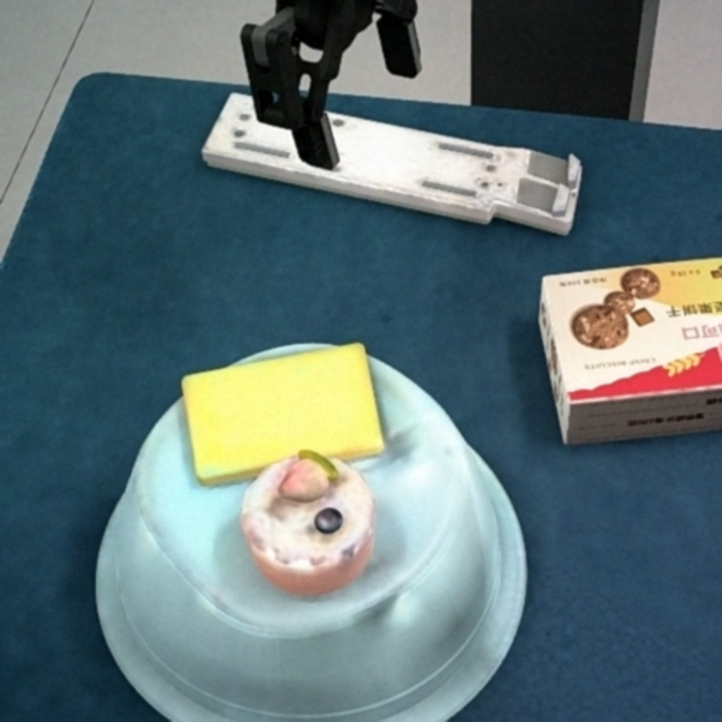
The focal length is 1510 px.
Along the camera's viewing axis, the white folding stand located at [529, 192] is 104.6 cm out.
The camera is separated from the round toy cake located at [306, 546] by 75.5 cm.
The estimated depth of the spot at pixel [631, 86] from the camera is 126.4 cm.
Measured from the camera, the closer of the spot at pixel [645, 96] and the yellow sponge block located at [240, 416] is the yellow sponge block located at [240, 416].
